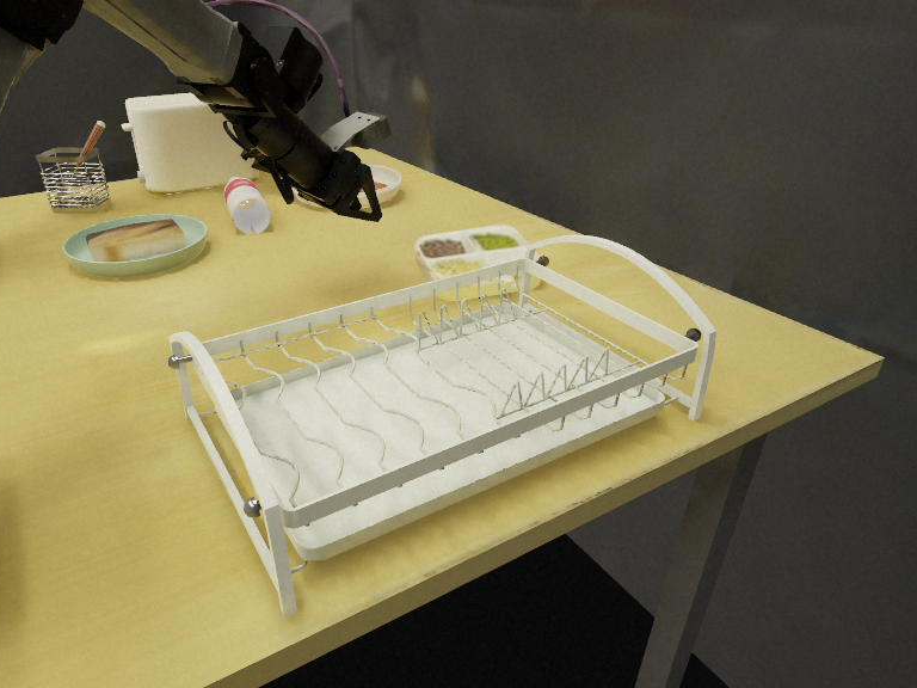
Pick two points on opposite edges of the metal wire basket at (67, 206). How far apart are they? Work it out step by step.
Actual size ≈ 13.0 cm
Opposite edges: (65, 146), (83, 213)
Apparent size = √((83 − 65)² + (213 − 146)²) = 69 px
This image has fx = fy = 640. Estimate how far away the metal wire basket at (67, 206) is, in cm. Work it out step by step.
Depth = focal length × actual size / apparent size = 640 × 13.0 / 69 = 120.6 cm
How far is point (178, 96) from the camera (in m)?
1.22
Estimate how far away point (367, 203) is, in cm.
112.1
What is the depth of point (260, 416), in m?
0.58
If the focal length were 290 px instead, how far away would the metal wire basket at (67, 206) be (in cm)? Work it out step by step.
Depth = focal length × actual size / apparent size = 290 × 13.0 / 69 = 54.6 cm
